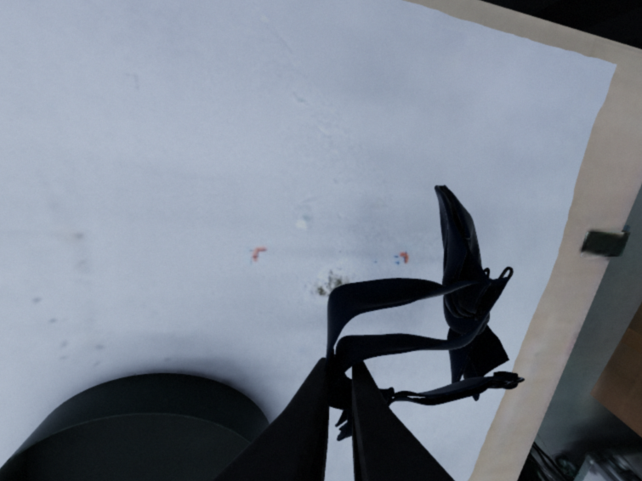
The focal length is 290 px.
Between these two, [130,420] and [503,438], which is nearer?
[130,420]

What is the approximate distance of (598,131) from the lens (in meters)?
0.204

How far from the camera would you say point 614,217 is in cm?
23.0

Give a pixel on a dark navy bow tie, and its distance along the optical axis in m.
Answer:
[469,336], 0.083 m

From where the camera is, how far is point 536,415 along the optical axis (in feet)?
0.976

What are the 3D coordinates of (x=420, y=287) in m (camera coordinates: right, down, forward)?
(0.035, 0.017, 0.095)

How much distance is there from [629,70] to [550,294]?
188 mm

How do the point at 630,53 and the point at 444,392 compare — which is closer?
the point at 444,392

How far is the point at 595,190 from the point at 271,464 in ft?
1.010

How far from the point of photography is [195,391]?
0.193m

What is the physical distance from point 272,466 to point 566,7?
2.129 feet

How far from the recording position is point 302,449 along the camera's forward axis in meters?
0.053

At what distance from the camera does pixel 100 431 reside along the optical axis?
0.679 ft

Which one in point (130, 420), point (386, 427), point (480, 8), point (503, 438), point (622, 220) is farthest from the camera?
point (503, 438)

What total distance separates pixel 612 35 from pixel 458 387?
0.840m

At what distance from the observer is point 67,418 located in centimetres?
17.7

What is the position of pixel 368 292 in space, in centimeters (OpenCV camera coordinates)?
(1.7, 1.7, 9.2)

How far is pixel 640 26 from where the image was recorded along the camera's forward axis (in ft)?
1.742
